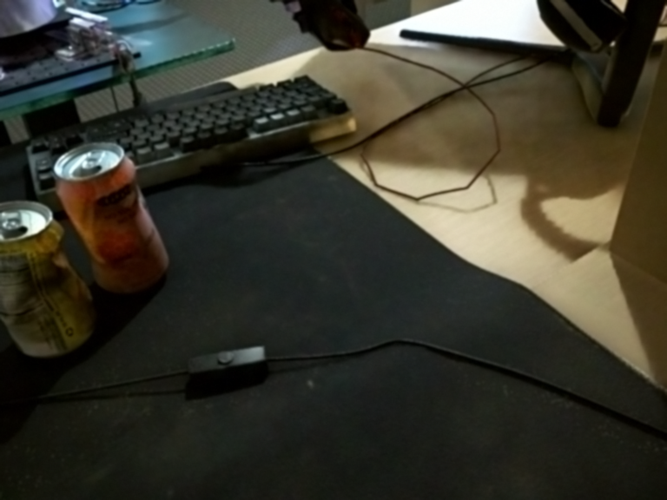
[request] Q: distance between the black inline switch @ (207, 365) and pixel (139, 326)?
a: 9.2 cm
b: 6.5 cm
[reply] a
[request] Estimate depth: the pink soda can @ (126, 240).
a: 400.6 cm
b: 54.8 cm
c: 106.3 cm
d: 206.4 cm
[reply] b
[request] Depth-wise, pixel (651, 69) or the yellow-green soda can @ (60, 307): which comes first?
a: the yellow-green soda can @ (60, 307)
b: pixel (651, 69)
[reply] a
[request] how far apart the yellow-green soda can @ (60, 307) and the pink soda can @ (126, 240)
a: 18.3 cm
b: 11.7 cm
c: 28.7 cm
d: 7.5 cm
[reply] d
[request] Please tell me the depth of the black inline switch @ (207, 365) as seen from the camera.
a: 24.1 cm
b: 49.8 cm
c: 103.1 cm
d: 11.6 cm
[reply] b
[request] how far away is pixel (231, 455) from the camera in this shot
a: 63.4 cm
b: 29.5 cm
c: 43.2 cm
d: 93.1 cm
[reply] c
